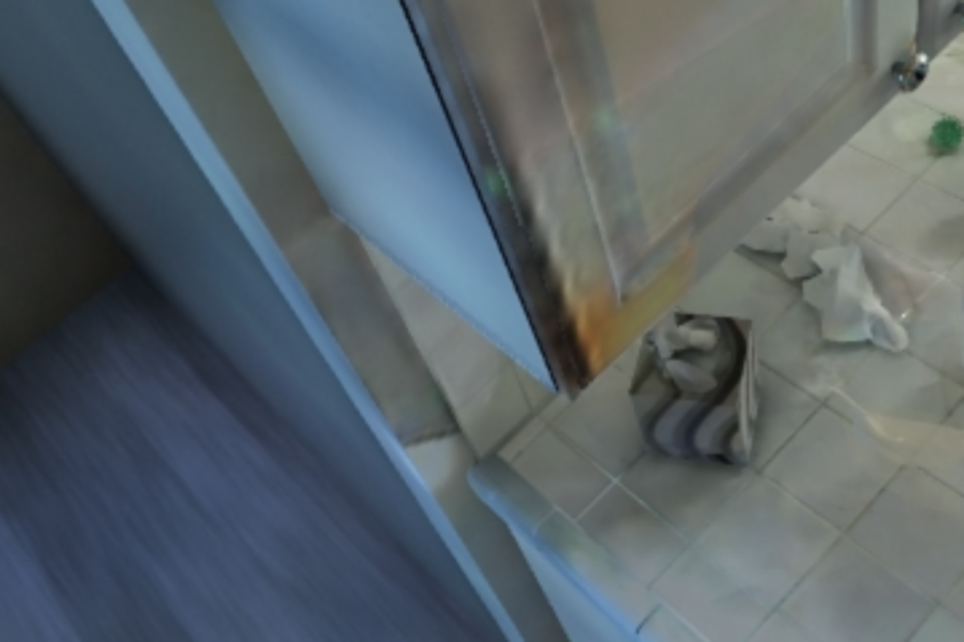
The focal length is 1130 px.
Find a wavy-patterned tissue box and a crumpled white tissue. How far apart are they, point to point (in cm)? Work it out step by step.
Wavy-patterned tissue box: at (723, 441), depth: about 122.1 cm
Crumpled white tissue: at (847, 275), depth: about 132.0 cm
Difference in the image plane: about 24.4 cm
Depth difference = 132.0 - 122.1 = 9.9 cm
Distance = sqrt(difference in the image plane^2 + depth difference^2) = sqrt(24.4^2 + 9.9^2) = 26.3 cm
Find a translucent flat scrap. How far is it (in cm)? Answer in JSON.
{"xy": [892, 441], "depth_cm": 121.6}
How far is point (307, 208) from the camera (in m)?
0.969
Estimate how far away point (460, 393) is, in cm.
124.7
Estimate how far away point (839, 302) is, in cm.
130.7
